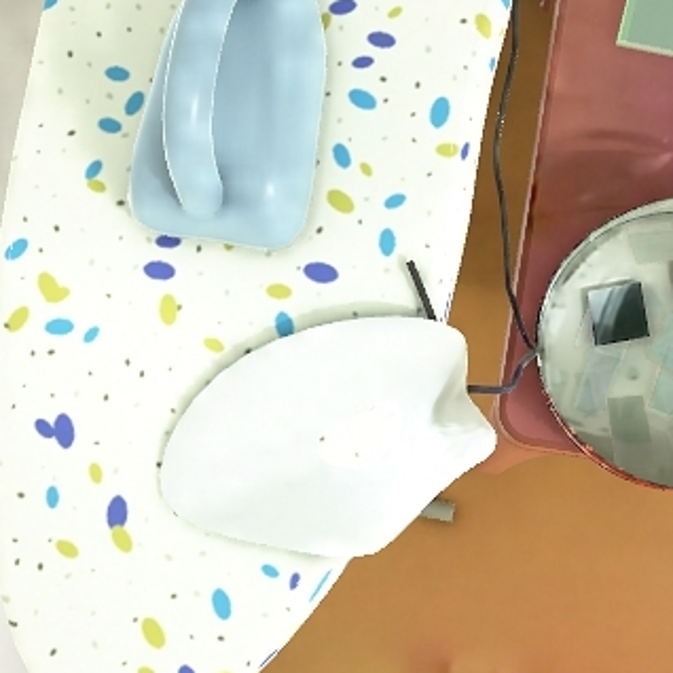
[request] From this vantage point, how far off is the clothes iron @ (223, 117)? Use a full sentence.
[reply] Seen from the camera, the clothes iron @ (223, 117) lies at a depth of 787 mm.
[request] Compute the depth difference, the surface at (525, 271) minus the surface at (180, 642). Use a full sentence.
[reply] Behind the surface at (180, 642), at a greater camera distance, sits the surface at (525, 271), by 313 mm.
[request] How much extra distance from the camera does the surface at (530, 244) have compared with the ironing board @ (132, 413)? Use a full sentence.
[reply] How much farther the surface at (530, 244) is than the ironing board @ (132, 413) from the camera: 289 mm.
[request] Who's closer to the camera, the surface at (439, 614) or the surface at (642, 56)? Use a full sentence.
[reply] Between the surface at (439, 614) and the surface at (642, 56), the one more in the foreground is the surface at (642, 56).
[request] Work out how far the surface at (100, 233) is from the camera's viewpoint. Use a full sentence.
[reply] The surface at (100, 233) is at a depth of 854 mm.
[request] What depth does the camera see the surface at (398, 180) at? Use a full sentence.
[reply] From the lens, the surface at (398, 180) is about 828 mm away.
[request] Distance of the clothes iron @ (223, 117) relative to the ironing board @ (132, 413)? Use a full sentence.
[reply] As the crow flies, the ironing board @ (132, 413) to the clothes iron @ (223, 117) is 214 mm.
